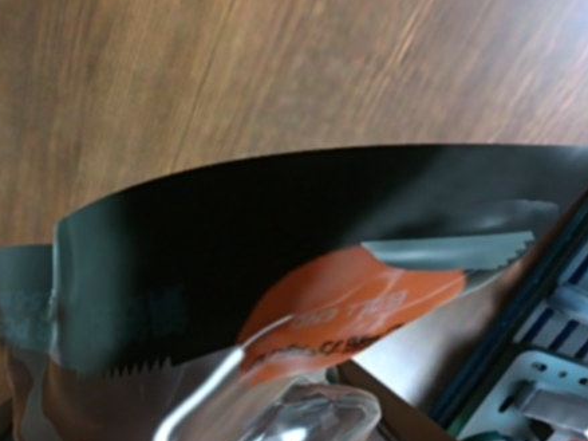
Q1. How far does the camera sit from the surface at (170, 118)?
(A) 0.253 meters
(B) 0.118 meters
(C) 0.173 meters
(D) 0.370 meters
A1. (A)

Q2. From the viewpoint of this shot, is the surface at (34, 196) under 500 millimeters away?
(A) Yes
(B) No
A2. (A)

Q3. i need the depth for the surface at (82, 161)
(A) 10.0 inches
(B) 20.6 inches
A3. (A)

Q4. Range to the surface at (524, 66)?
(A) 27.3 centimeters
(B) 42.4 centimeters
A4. (A)

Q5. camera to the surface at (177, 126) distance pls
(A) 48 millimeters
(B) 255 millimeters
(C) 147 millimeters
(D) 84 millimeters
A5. (B)

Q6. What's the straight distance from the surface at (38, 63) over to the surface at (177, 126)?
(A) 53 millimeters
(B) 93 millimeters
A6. (B)

